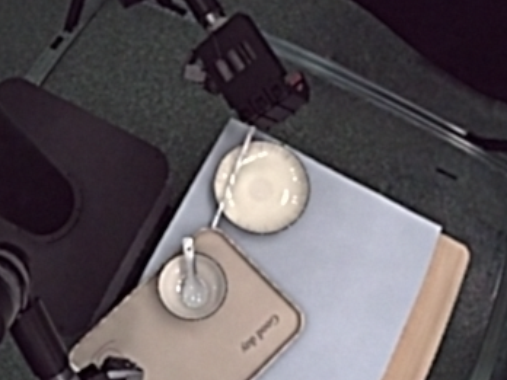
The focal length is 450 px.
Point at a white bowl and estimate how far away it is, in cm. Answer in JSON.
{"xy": [178, 271], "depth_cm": 78.0}
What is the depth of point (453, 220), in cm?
160.4
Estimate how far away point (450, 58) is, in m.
1.698
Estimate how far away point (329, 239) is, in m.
0.854
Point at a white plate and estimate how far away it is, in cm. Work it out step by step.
Location: (260, 210)
Opposite edges: (253, 232), (288, 148)
Size in the image = sqrt((288 - 253)^2 + (232 - 148)^2) = 91 px
Actual size ≈ 17.7 cm
Depth = focal length * actual size / size in the image = 450 * 17.7 / 91 = 87.5 cm
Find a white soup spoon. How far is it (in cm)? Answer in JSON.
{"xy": [193, 293], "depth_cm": 77.3}
